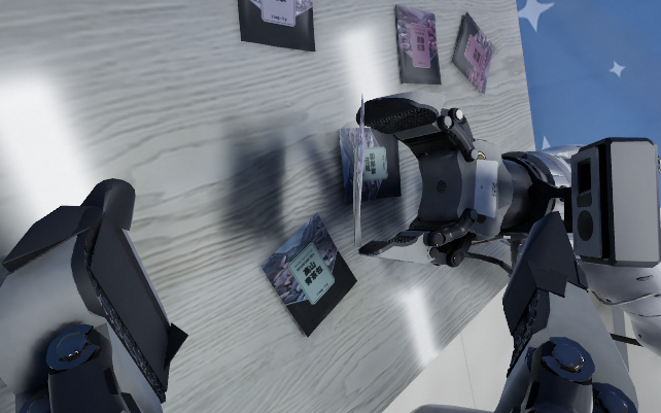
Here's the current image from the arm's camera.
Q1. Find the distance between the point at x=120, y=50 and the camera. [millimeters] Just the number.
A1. 280

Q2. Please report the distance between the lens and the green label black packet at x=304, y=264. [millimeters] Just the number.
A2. 389

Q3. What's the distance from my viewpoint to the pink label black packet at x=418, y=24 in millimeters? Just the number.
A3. 490

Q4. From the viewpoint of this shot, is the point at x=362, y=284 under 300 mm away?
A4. no

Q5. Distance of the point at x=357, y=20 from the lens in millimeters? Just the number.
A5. 431

